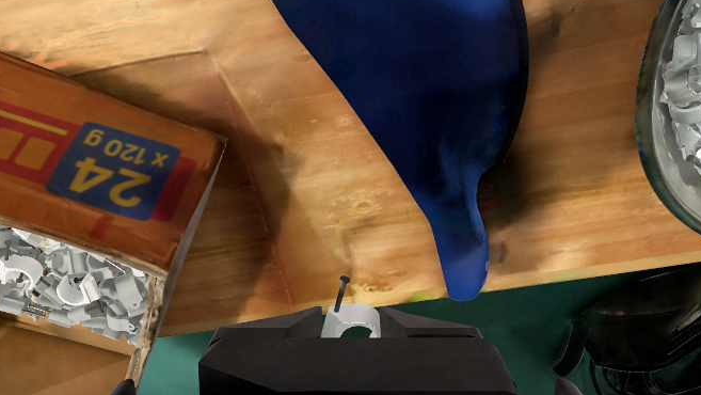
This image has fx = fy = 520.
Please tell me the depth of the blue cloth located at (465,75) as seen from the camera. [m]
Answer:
About 0.281 m
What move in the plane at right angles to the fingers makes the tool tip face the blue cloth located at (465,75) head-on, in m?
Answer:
0.061 m right and 0.093 m up
